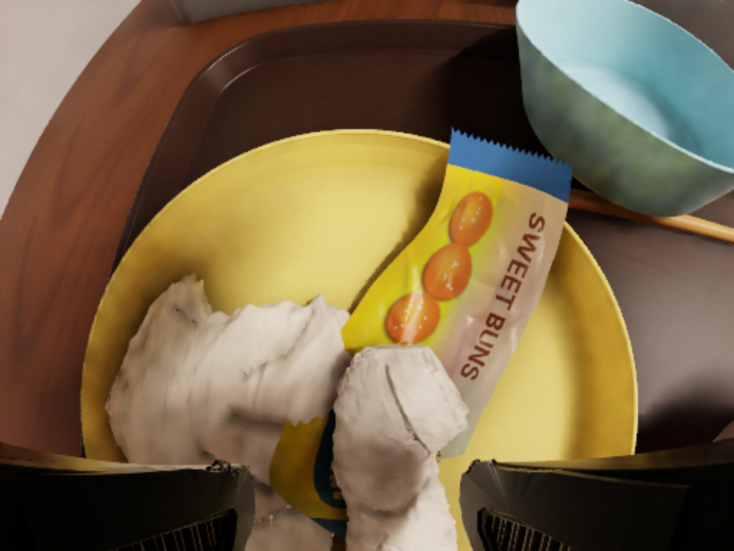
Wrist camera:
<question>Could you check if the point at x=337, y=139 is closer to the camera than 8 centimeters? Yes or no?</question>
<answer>No</answer>
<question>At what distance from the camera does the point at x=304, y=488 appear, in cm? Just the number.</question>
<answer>9.1</answer>
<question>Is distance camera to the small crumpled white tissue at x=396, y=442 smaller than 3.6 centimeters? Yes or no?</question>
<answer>No</answer>
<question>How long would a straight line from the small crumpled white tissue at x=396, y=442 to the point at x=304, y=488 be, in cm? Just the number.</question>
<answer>3.1</answer>
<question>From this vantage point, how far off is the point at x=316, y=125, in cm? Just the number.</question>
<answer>15.4</answer>
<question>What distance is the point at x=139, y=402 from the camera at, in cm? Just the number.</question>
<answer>10.2</answer>
